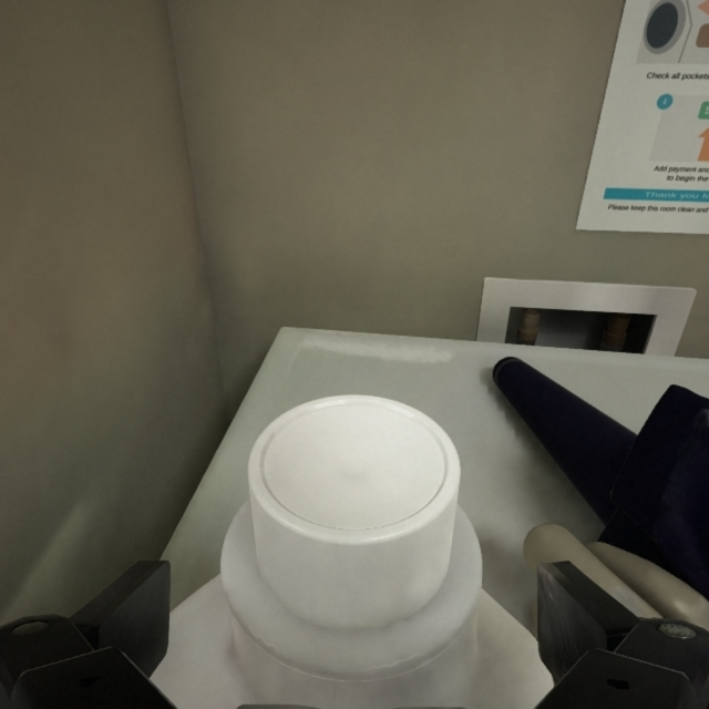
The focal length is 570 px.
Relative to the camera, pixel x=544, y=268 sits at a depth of 77.5cm.
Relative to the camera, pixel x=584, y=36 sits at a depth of 62.6cm.
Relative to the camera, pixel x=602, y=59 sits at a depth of 63.6cm.
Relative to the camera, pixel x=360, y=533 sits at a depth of 10.5cm.
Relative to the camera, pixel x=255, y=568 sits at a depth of 13.1cm.
